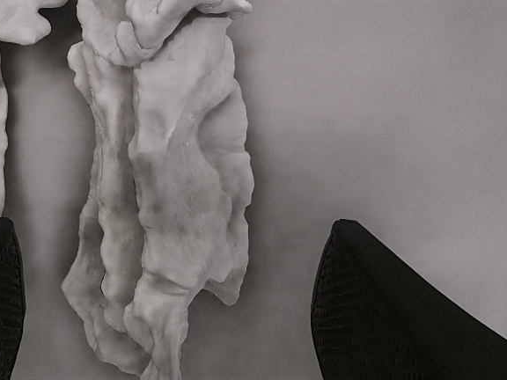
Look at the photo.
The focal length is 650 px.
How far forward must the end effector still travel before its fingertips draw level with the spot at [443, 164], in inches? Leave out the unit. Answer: 1.4
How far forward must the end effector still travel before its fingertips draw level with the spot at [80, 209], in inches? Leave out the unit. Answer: 1.3
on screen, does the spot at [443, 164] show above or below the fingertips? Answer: Above
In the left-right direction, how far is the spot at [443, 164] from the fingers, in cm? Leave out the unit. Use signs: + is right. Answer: 6.3
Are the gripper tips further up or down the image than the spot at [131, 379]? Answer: Up
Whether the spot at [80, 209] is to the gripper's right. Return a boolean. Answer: False
